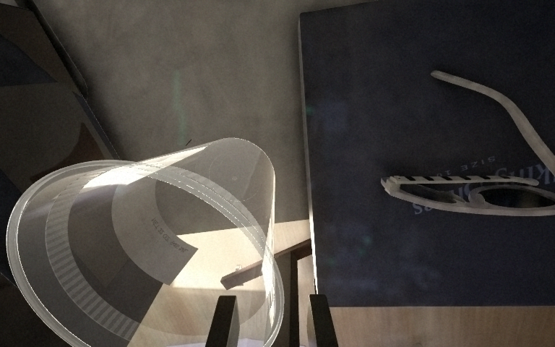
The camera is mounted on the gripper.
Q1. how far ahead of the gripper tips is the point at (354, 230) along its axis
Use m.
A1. Approx. 0.103 meters.

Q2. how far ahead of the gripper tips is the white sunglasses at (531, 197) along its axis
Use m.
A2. Approx. 0.071 meters.

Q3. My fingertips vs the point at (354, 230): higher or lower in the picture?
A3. In the picture, the fingertips appear lower than the point at (354, 230).

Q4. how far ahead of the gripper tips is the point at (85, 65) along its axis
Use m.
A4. Approx. 0.155 meters.

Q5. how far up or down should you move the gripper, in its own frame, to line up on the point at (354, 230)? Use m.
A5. Move the gripper 0.029 meters down.

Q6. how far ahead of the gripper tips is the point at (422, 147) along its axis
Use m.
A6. Approx. 0.099 meters.

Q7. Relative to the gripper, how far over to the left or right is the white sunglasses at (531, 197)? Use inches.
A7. Roughly 7.2 inches to the right.

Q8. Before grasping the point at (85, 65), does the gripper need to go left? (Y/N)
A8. Y.

